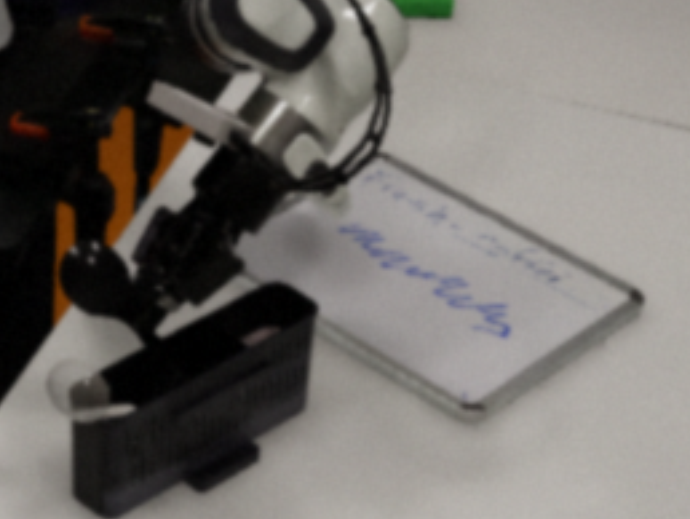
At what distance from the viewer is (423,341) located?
2.23 metres

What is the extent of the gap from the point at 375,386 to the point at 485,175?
39.9 centimetres

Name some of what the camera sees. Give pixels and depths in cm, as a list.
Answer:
- black container (239,402): 206.0 cm

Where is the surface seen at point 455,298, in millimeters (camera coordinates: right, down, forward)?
(109, 39, 2298)

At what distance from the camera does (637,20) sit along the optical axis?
2818 millimetres

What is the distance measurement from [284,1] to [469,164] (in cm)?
59.2

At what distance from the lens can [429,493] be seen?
2.07 m

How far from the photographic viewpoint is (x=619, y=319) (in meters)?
2.29

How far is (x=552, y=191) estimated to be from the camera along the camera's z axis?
2493 millimetres

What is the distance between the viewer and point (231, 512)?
2.02 meters

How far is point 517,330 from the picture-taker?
226.3 cm

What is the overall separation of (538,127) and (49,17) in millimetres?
559

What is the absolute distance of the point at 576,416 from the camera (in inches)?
85.93

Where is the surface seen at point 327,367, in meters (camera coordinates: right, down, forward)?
(-0.017, 0.103, 2.206)

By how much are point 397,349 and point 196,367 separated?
0.23 meters
